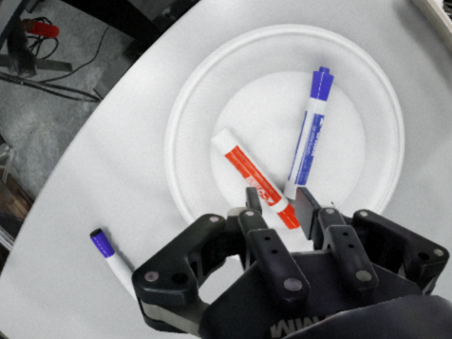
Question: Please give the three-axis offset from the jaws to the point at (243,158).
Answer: Left: 0.020 m / up: 0.017 m / forward: 0.045 m

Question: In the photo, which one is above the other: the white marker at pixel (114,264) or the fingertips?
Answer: The fingertips

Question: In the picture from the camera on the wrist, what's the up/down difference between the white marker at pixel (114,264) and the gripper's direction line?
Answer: Down: 0.109 m

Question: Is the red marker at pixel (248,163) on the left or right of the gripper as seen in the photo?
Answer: Left

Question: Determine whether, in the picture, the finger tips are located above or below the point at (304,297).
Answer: Above

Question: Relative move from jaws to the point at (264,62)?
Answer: Left: 0.003 m / up: 0.099 m / forward: 0.054 m

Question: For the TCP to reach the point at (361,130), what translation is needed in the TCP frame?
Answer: Right: 0.098 m / up: 0.041 m / forward: 0.063 m

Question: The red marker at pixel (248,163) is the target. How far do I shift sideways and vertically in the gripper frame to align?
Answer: Left: 0.016 m / up: 0.012 m

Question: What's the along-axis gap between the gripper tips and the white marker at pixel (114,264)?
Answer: 0.046 m

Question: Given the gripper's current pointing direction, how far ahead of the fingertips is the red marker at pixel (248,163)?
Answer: 0.045 m

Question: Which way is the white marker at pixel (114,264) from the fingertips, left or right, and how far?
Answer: Left: 0.164 m

